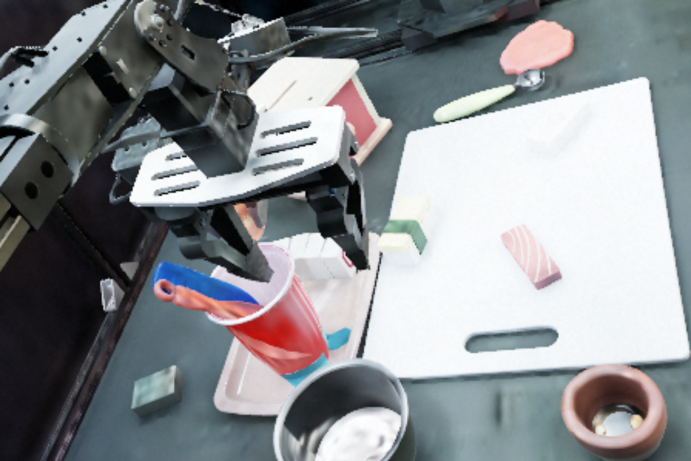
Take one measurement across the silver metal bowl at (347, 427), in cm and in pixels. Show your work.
Physical size ≈ 11.9 cm
Edge pixels: (274, 454), (411, 418)
Size in pixels = √((411 - 274)² + (454 - 418)²) = 142 px
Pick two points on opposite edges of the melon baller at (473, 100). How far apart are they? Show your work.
Physical size ≈ 13.6 cm
Edge pixels: (433, 116), (544, 75)
Size in pixels = √((544 - 433)² + (116 - 75)²) = 118 px
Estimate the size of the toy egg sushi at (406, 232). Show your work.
Physical size ≈ 8.3 cm
Edge pixels: (391, 264), (426, 194)
Size in pixels = √((426 - 391)² + (264 - 194)²) = 78 px
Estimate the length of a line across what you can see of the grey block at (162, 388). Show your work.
Physical size ≈ 5.7 cm
Edge pixels: (132, 401), (181, 381)
Size in pixels = √((181 - 132)² + (401 - 381)²) = 53 px
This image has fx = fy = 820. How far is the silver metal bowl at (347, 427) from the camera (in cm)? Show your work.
Depth = focal length · physical size / size in pixels = 820 · 11.9 / 142 = 68.7 cm
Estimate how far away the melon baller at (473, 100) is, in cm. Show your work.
Depth = focal length · physical size / size in pixels = 820 · 13.6 / 118 = 94.5 cm
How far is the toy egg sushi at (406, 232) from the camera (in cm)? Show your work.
Depth = focal length · physical size / size in pixels = 820 · 8.3 / 78 = 87.3 cm
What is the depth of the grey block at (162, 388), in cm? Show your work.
Depth = focal length · physical size / size in pixels = 820 · 5.7 / 53 = 88.2 cm
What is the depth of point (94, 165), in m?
1.071
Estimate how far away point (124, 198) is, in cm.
69.8
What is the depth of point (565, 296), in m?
0.709
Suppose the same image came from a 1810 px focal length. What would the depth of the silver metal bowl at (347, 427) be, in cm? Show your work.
Depth = focal length · physical size / size in pixels = 1810 · 11.9 / 142 = 151.7 cm
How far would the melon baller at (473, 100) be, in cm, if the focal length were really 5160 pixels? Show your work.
Depth = focal length · physical size / size in pixels = 5160 · 13.6 / 118 = 594.7 cm
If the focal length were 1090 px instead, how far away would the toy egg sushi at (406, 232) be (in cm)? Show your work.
Depth = focal length · physical size / size in pixels = 1090 · 8.3 / 78 = 116.0 cm
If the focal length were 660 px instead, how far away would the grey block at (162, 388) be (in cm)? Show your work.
Depth = focal length · physical size / size in pixels = 660 · 5.7 / 53 = 71.0 cm
